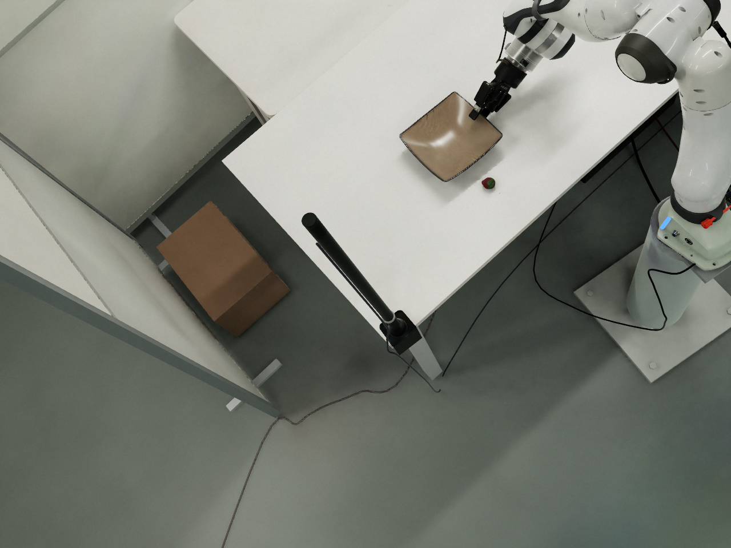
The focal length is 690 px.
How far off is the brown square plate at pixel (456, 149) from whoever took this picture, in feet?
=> 6.2 feet
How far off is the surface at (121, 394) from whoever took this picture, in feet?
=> 9.0 feet
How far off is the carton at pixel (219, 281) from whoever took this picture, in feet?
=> 8.4 feet
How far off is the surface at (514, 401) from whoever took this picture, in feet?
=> 7.9 feet
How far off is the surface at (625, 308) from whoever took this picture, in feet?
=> 7.9 feet
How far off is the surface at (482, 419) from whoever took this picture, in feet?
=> 7.9 feet
